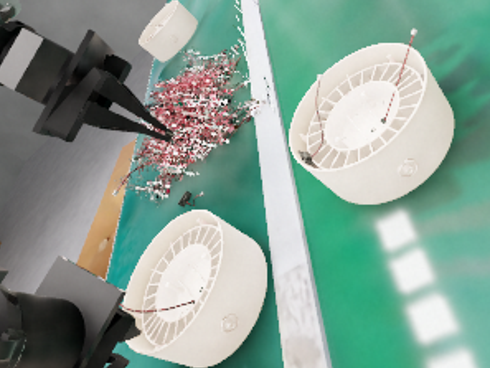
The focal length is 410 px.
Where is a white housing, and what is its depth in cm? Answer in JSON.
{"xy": [195, 286], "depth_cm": 42.7}
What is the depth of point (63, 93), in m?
0.360
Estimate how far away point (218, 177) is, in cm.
56.0
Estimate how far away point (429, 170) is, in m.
0.348
